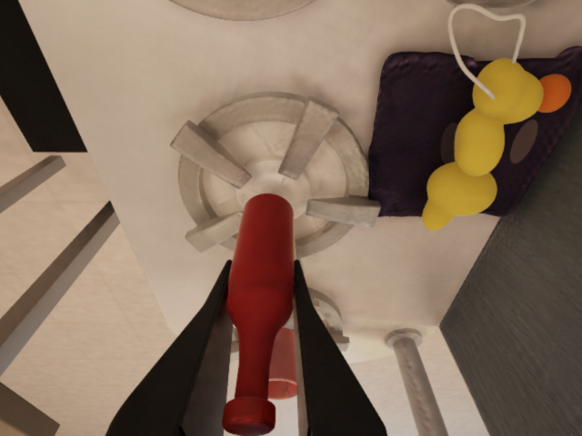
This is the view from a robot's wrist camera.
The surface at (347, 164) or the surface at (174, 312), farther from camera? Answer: The surface at (174, 312)
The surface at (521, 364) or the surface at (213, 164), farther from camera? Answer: The surface at (521, 364)
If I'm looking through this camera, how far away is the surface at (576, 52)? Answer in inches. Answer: 5.7 in
